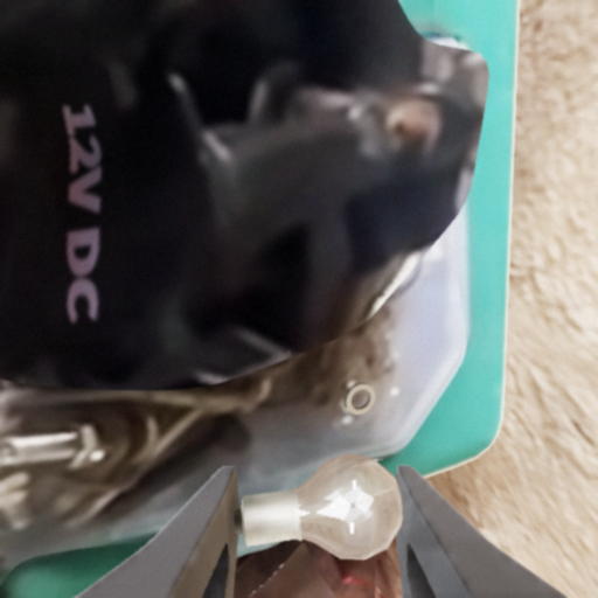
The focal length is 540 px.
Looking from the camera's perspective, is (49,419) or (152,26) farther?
(49,419)

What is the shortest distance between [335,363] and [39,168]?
83 mm

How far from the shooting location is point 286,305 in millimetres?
88

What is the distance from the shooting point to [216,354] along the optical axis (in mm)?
84

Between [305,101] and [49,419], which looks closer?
[305,101]

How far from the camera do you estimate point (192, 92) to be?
90mm

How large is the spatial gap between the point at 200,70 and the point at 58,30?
23 millimetres

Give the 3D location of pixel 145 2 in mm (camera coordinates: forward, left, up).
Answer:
(88, 25, 48)

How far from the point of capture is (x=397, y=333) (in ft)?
0.486

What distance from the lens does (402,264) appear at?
0.096m

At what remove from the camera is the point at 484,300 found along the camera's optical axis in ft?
0.533

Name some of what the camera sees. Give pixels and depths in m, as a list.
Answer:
- small clear glass bulb [359, 493]: 0.100 m
- small bushing [362, 410]: 0.148 m

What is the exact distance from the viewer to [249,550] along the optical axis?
0.148 m

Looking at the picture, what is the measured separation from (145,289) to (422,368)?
0.094 meters

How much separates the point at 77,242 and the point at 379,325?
83mm

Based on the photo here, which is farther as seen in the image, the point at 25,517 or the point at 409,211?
the point at 25,517

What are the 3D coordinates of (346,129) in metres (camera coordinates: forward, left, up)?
(0.094, -0.008, 0.030)

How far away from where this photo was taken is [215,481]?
0.101m
